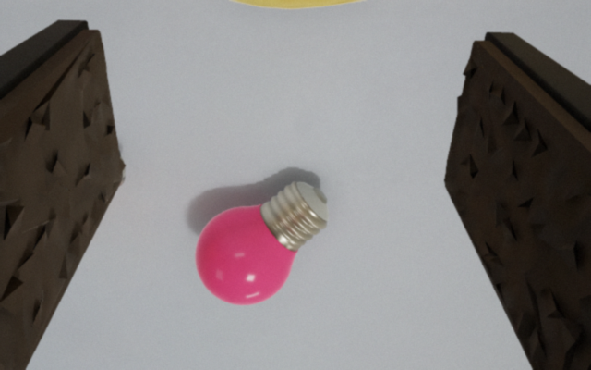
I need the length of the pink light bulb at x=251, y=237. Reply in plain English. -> Roughly 0.060 metres at its longest.
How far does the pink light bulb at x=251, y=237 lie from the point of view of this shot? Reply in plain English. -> Around 0.221 metres.
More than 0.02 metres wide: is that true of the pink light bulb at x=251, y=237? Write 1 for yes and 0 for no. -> 1
